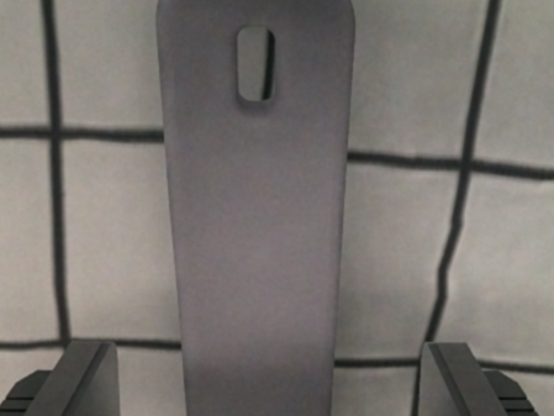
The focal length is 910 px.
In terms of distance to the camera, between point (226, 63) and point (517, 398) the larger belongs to point (517, 398).
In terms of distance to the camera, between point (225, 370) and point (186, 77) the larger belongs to point (225, 370).
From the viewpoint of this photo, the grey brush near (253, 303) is 5.4 inches away.
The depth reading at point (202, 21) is 4.5 inches.
